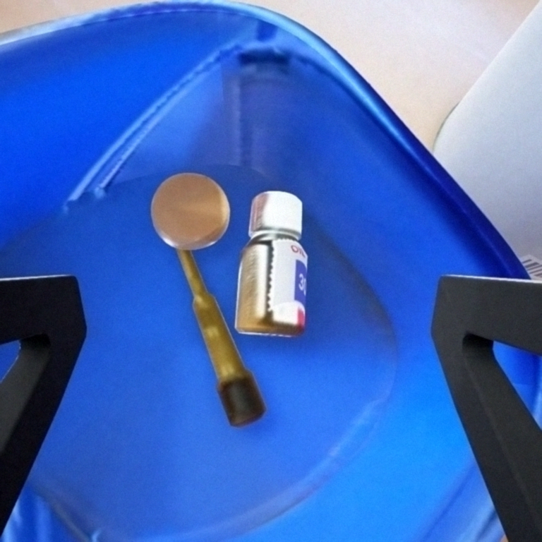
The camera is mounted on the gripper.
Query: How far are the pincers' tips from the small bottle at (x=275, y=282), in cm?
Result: 10.5 centimeters
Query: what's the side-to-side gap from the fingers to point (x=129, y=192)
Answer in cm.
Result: left by 7.6 centimeters
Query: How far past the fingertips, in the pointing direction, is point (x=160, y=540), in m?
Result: 0.055 meters
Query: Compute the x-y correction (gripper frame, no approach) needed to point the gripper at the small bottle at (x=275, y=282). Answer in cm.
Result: right by 0.5 centimeters and down by 3.9 centimeters
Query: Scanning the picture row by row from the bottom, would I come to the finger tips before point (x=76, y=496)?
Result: no
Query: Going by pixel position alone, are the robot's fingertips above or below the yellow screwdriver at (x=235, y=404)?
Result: above
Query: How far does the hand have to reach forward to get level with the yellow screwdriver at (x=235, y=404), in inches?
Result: 3.1 inches
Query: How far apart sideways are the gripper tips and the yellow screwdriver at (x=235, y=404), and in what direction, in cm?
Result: left by 1.4 centimeters
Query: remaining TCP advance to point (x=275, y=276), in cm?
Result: 9.9 centimeters
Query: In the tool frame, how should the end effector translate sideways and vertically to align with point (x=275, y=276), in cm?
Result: right by 0.5 centimeters and down by 3.7 centimeters
